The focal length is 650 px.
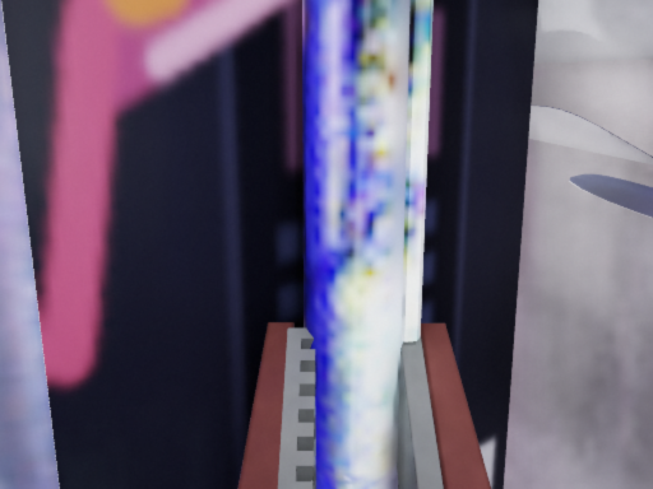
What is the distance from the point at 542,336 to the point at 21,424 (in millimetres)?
129

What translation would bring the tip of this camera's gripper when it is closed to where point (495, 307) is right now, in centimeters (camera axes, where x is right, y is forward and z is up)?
(3.3, 4.2, 0.5)

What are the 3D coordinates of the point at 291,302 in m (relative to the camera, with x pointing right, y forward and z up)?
(-0.006, 0.108, -0.010)

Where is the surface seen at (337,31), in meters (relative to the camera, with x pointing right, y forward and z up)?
(0.001, 0.079, 0.026)

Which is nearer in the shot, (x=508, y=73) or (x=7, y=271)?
(x=7, y=271)

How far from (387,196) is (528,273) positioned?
10.3 centimetres

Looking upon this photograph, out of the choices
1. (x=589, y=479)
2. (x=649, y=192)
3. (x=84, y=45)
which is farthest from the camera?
(x=589, y=479)

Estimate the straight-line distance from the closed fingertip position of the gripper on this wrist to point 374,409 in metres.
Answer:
0.010

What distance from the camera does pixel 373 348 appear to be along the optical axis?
0.292 ft

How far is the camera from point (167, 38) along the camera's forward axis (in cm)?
8.6

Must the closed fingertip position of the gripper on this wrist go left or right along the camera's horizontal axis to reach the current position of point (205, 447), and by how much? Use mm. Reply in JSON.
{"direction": "left", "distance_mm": 23}

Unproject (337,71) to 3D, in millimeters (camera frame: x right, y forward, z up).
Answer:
(1, 80, 21)

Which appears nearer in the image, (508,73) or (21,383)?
(21,383)

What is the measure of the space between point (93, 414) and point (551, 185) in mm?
121

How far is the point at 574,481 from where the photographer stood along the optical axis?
0.164 metres

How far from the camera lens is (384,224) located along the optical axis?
0.279 ft

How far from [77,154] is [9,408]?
0.112 ft

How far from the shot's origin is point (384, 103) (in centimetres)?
8.1

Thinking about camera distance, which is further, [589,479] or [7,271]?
[589,479]

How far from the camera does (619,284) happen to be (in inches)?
5.68

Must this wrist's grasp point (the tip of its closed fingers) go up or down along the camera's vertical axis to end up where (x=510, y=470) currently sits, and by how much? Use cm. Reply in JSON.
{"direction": "down", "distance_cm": 4.7}

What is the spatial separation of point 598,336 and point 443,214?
55 millimetres

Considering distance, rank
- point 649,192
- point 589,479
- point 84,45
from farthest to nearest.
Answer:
point 589,479, point 649,192, point 84,45

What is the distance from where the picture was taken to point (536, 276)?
172 mm

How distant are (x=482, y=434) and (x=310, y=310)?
0.077 meters

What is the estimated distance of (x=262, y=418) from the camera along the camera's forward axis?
82mm

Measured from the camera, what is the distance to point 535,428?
17.8 centimetres
